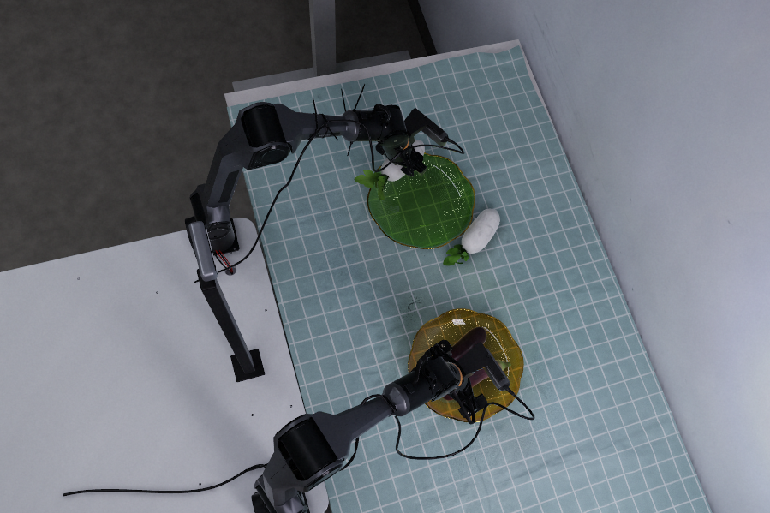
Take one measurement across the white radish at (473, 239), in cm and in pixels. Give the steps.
Real span: about 16.3 cm
Edges: (452, 265), (497, 212)
Span in pixels = sqrt((497 - 452)^2 + (265 - 212)^2) = 70 px
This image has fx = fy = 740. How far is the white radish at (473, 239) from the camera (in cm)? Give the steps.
Distance from the camera = focal length * real span / span in pixels = 740 * 16.3 / 70 = 172.3 cm
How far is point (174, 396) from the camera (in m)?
1.518
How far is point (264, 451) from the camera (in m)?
1.504
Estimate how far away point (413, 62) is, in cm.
185.7
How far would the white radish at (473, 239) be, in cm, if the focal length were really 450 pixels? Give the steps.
Distance from the camera = focal length * real span / span in pixels = 450 * 16.3 / 70 = 104.8 cm
